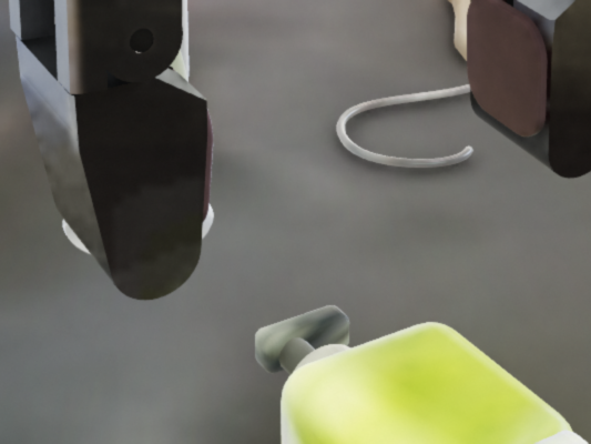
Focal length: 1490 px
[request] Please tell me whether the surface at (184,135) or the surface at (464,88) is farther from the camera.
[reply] the surface at (464,88)
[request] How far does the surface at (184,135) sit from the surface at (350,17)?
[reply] around 416 mm
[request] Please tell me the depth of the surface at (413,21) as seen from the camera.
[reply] around 702 mm
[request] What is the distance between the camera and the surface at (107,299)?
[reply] around 494 mm
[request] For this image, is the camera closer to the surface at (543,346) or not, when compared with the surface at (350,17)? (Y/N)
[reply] Y
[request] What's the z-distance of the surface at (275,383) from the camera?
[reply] around 452 mm
